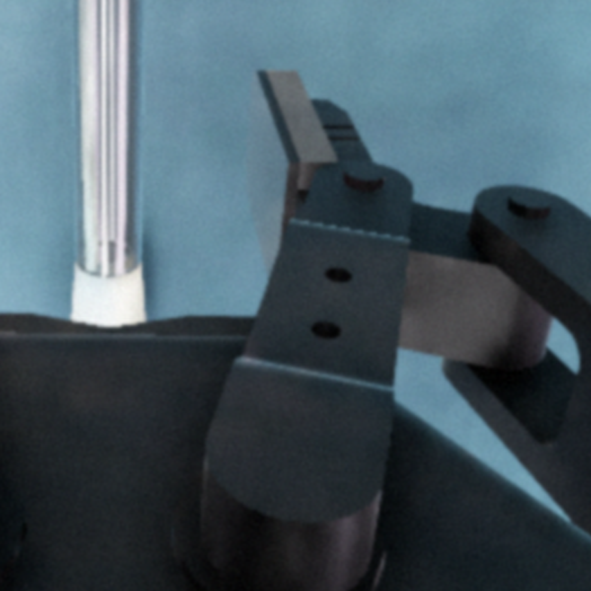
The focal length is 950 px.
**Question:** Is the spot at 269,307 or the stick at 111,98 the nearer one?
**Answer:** the spot at 269,307

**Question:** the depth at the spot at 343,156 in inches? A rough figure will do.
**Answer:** 5 inches

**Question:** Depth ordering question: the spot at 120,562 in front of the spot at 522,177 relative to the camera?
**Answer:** yes

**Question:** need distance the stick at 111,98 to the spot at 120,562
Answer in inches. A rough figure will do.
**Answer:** 5 inches

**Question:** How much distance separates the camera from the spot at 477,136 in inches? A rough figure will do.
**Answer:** 9 inches

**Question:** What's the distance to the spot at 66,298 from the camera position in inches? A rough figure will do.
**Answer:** 9 inches

